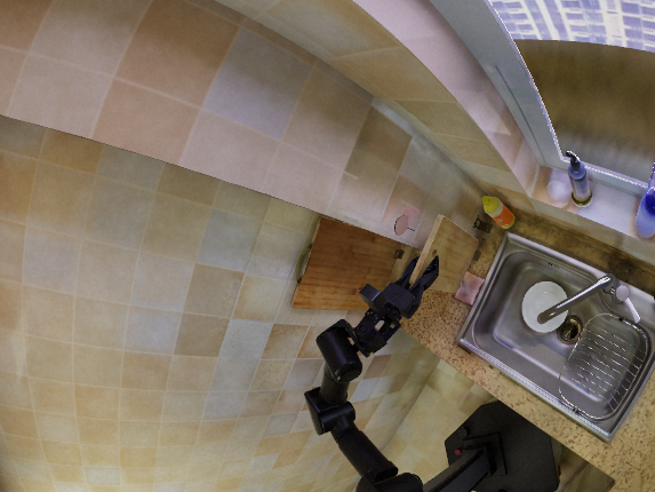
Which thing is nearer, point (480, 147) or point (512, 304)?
point (480, 147)

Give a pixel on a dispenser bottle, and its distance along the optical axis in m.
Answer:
(583, 198), 0.582 m

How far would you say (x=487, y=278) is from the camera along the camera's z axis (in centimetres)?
100.5

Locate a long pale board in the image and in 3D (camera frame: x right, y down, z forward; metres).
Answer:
(450, 270), at (0.355, 0.070, 0.847)

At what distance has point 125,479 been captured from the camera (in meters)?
0.807

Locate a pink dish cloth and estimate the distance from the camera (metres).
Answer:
(465, 293), 1.049 metres

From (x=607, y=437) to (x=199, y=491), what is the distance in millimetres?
1645

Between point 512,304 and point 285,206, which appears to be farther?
point 512,304

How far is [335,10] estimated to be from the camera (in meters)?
0.317

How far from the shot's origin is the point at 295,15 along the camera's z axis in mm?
357

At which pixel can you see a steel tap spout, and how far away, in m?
(548,315), 0.548 m

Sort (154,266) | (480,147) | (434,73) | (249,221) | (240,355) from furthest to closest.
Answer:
1. (240,355)
2. (249,221)
3. (154,266)
4. (480,147)
5. (434,73)

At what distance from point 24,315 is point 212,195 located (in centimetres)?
60.5

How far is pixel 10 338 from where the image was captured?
1.587ft

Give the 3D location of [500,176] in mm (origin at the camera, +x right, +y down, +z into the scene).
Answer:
(452, -181, 715)

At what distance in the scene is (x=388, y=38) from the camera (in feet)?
1.123

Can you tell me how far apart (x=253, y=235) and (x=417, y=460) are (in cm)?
197.6

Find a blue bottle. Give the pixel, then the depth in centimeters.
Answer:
[650,206], 36.1 centimeters

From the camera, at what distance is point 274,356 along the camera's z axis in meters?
1.023

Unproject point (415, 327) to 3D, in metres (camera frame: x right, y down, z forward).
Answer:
(0.356, 0.328, 1.191)

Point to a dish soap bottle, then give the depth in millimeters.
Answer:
[505,223], 937 millimeters

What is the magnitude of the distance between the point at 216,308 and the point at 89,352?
15.82 inches

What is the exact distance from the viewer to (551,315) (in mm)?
541
